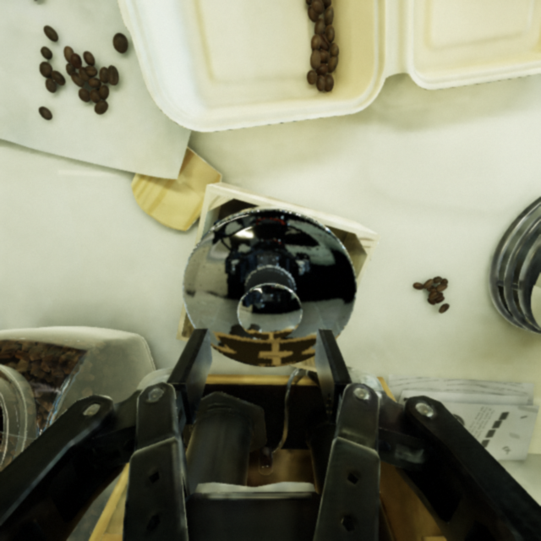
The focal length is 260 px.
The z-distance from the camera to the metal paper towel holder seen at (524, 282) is 23.5 cm.
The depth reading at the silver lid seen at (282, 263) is 17.5 cm.
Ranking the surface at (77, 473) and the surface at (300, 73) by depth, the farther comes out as the surface at (300, 73).
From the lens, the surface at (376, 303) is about 27.6 cm away.
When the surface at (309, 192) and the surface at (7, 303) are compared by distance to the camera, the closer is the surface at (309, 192).
